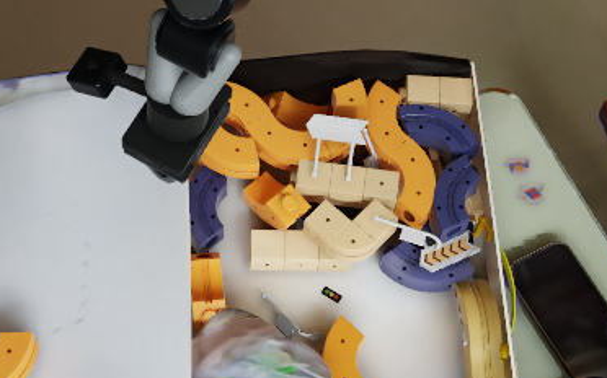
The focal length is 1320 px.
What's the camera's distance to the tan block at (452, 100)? 1.43 m
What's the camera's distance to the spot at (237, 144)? 1.39 m
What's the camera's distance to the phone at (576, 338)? 1.38 m
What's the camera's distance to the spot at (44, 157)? 1.39 m
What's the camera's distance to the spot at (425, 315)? 1.39 m
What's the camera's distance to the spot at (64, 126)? 1.41 m
